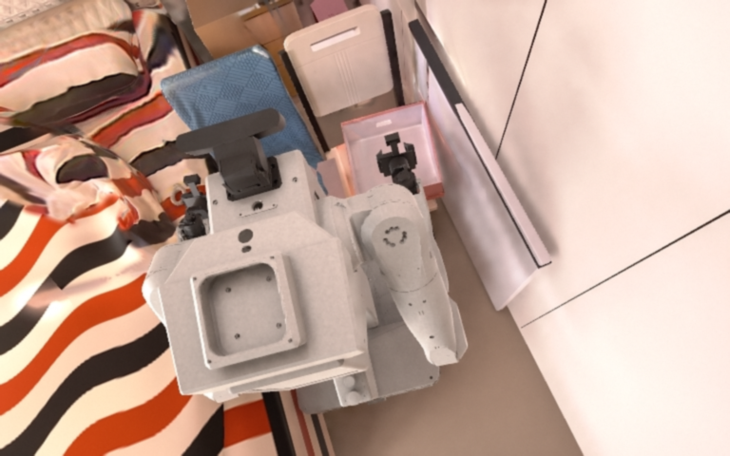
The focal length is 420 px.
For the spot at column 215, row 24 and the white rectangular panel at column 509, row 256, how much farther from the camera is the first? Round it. Just about 0.39 meters.
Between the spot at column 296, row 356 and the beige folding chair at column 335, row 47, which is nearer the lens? The spot at column 296, row 356 is closest.
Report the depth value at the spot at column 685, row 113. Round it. 0.53 meters from the camera.
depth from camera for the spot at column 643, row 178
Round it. Approximately 0.66 meters.
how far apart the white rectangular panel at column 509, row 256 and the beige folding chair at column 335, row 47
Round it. Best guess: 0.82 meters.
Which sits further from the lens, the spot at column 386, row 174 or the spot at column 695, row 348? It's the spot at column 386, row 174.
